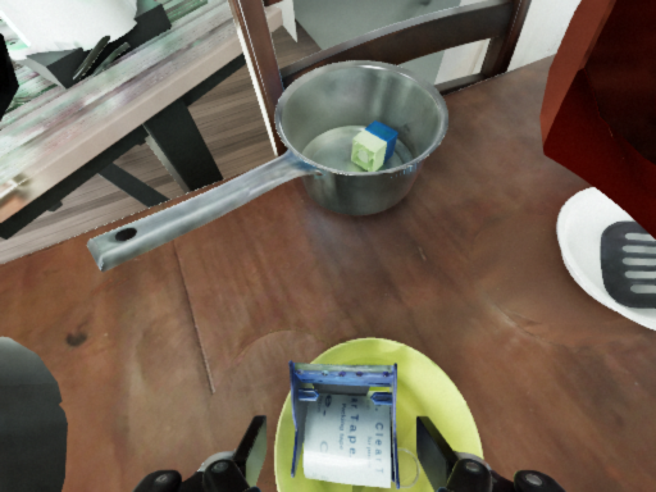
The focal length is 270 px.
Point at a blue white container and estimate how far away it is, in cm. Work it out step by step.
Location: (345, 451)
Edges: (294, 425), (395, 423)
Span in the image = √((395 - 294)² + (425 - 423)²) = 101 px
Physical span ≈ 5.9 cm
Depth = focal length · physical span / span in the image = 270 · 5.9 / 101 = 15.8 cm
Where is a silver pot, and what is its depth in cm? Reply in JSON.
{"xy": [367, 92], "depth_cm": 30.0}
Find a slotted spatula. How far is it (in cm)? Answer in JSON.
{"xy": [609, 236], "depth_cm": 26.0}
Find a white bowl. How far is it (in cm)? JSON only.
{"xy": [598, 212], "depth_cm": 26.3}
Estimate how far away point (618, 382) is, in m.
0.211
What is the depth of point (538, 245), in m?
0.267
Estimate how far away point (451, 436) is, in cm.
17.9
